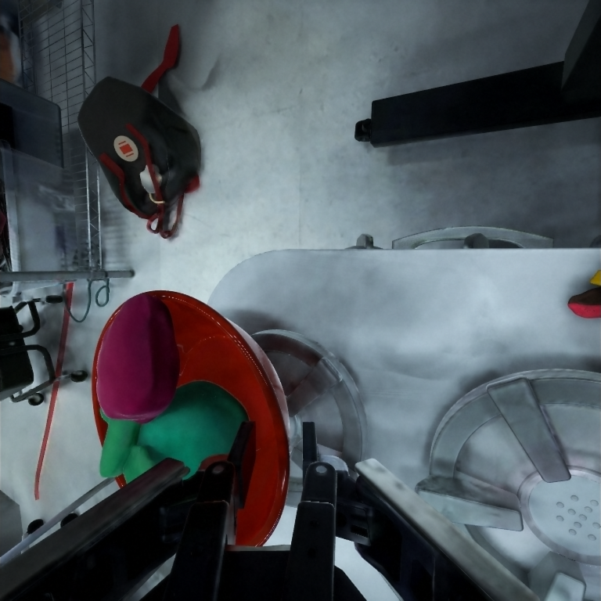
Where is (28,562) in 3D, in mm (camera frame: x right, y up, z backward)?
(-69, -66, -78)

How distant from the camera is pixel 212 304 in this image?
0.848 ft

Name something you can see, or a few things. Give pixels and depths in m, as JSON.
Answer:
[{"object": "pink beet", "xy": [135, 383], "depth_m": 0.154}, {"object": "black wheeled furniture", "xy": [16, 372], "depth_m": 1.066}, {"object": "backpack", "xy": [157, 150], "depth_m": 0.792}]

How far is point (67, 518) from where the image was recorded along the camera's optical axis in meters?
1.353

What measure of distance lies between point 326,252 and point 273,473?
0.143 m

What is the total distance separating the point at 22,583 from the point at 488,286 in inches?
7.99

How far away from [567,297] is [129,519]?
0.664 feet

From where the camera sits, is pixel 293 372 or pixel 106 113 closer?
pixel 293 372

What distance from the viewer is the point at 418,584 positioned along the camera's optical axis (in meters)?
0.093

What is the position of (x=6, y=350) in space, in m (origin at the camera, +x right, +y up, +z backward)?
(-1.004, -0.172, -1.051)

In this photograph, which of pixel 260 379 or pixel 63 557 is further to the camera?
pixel 260 379

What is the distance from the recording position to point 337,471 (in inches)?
4.97

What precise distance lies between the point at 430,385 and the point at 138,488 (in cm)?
15.4

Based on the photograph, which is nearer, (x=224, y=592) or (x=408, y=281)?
(x=224, y=592)

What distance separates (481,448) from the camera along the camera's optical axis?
0.167m

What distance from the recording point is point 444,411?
0.180 m

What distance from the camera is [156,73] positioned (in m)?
0.875

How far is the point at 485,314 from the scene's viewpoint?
165mm
